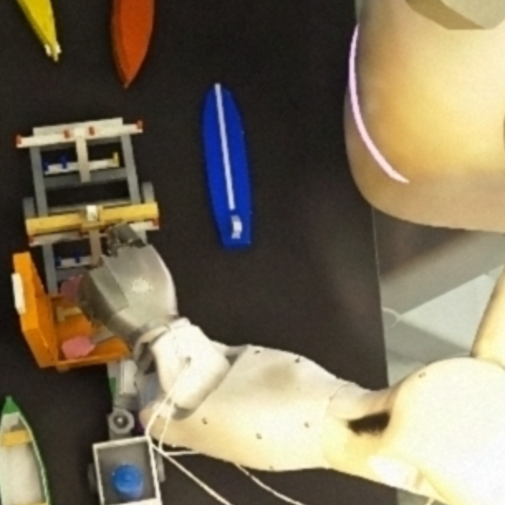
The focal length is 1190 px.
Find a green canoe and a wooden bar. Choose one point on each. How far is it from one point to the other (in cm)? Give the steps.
Green canoe: pixel (15, 482), depth ~ 143.1 cm
Wooden bar: pixel (129, 216), depth ~ 136.5 cm
Offset across the image ~ 34.9 cm
Depth offset = 143.1 - 136.5 = 6.6 cm
Distance = sqrt(offset across the image**2 + depth offset**2) = sqrt(34.9**2 + 6.6**2) = 35.5 cm
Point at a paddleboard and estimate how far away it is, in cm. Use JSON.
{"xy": [226, 187], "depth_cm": 158.9}
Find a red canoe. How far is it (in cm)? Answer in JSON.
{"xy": [131, 37], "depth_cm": 163.9}
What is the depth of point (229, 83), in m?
1.67
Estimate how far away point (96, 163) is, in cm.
152.5
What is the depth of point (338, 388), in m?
1.09
